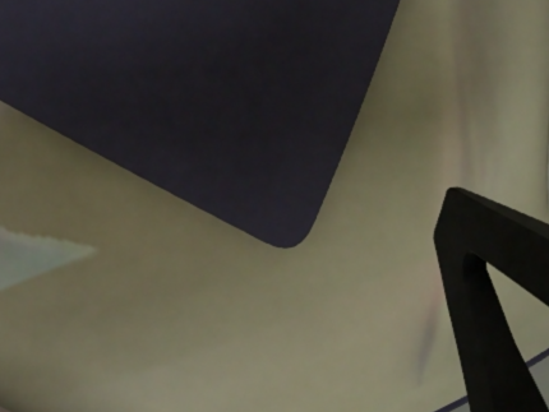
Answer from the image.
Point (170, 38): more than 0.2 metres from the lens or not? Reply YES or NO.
NO
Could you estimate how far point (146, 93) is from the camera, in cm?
12.3 centimetres
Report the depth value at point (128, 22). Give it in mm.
108 millimetres
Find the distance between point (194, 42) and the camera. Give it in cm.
11.8 centimetres
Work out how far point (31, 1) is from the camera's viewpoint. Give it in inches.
3.8 inches
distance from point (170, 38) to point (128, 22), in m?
0.012 metres
